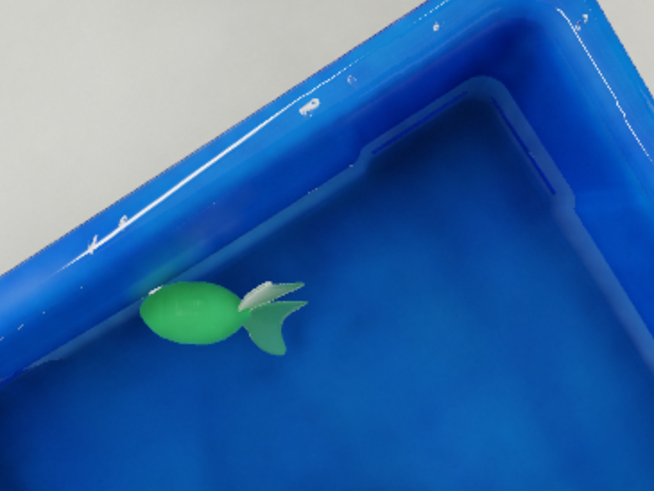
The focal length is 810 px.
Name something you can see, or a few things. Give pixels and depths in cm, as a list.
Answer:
- green toy fish (178,316): 19.2 cm

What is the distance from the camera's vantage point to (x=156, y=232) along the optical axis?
0.476 ft

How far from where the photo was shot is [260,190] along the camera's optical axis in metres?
0.155

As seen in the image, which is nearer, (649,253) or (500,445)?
(649,253)

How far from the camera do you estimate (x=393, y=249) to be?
224mm

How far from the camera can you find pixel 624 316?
0.209 metres

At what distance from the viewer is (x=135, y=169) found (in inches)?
9.06

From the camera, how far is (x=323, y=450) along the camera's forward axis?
8.92 inches

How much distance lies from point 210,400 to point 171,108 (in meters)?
0.082

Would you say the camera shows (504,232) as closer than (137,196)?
No

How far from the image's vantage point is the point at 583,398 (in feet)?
0.728

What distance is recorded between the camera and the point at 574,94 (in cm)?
14.7

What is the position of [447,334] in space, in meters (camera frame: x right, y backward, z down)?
(0.033, -0.224, 0.025)

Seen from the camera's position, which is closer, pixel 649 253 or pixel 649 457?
pixel 649 253

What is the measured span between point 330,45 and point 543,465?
0.430ft

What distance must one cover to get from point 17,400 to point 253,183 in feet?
0.404

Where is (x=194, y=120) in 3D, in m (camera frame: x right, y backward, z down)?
(-0.036, -0.229, -0.034)
